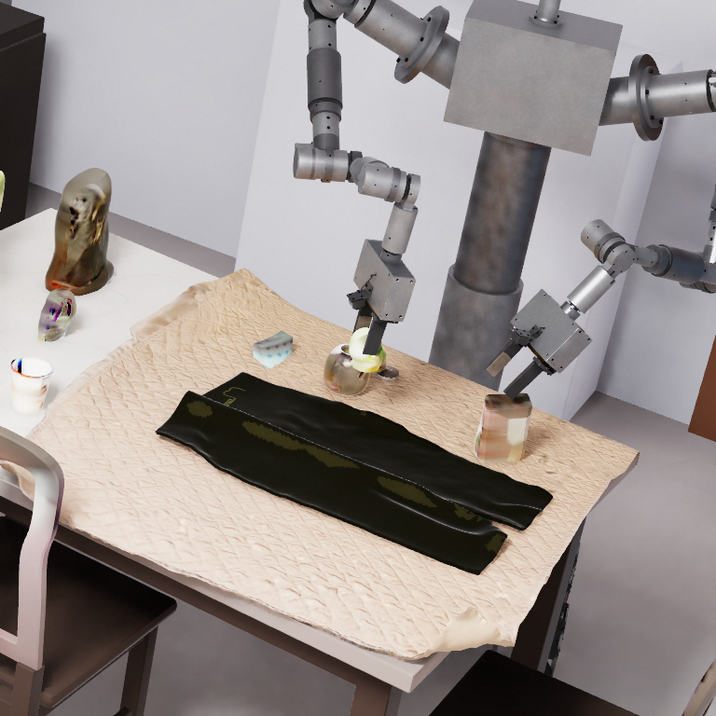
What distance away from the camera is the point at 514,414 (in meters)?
3.71

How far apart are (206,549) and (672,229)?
253.6cm

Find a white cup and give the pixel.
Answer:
(30, 401)

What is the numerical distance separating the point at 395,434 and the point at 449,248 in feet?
5.81

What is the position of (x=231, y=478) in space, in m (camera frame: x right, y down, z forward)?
(-0.213, 0.204, 3.538)

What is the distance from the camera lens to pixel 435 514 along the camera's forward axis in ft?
11.63

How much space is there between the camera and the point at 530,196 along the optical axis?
413.3 cm

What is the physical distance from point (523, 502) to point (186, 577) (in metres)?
0.66

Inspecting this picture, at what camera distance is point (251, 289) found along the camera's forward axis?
4.12 meters

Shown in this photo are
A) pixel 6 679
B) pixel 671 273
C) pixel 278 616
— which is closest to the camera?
pixel 278 616

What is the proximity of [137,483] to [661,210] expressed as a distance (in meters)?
2.44

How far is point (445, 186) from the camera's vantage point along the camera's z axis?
5409mm

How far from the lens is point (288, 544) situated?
338.7 centimetres

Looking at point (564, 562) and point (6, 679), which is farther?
point (564, 562)

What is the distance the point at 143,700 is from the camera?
3866 millimetres

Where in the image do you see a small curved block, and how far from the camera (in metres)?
(265,349), 3.916 metres

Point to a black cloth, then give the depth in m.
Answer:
(358,481), 3.571 m

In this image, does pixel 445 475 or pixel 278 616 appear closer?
pixel 278 616

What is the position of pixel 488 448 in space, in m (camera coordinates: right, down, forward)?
(0.231, 0.162, 3.726)

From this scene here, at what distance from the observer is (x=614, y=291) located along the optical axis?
18.261 feet
